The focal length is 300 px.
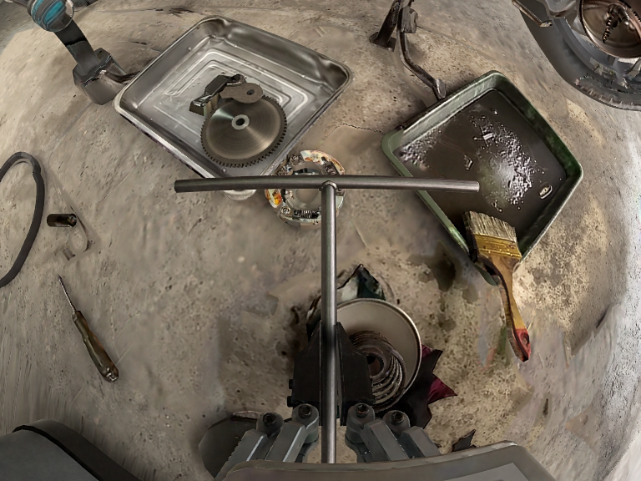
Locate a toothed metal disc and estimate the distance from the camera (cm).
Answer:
(261, 124), 37.5 cm

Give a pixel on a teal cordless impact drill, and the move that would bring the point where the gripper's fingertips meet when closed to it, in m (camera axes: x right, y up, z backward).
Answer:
(102, 74), offset (-0.374, 0.327, -0.187)

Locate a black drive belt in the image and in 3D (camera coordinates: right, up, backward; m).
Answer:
(22, 260), at (-0.537, -0.035, -0.339)

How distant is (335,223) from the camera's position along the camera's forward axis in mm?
170

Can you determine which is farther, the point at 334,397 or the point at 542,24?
the point at 542,24

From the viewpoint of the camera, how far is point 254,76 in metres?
0.412

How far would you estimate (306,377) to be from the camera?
114 mm

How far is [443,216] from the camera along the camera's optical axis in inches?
12.75

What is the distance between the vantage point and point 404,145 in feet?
1.229

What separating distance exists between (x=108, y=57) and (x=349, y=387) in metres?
0.599

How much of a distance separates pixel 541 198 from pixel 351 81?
33.1 centimetres

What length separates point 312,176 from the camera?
0.174 meters

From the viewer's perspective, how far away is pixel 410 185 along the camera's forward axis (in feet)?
0.572

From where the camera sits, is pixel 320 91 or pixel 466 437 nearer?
pixel 466 437

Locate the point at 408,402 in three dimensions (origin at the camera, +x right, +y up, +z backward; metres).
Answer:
(0.104, -0.191, -0.303)

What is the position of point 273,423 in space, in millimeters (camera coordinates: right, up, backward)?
(-16, -64, -89)

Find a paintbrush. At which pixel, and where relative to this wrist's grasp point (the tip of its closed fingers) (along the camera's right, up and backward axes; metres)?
(501,242), offset (0.212, 0.044, -0.148)

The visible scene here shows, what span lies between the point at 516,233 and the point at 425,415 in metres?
0.269

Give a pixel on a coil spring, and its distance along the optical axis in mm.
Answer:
(357, 340), 239 mm

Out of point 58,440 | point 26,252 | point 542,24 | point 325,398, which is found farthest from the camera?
point 26,252

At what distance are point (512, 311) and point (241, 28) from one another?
557 mm

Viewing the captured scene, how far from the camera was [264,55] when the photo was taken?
42.0 cm
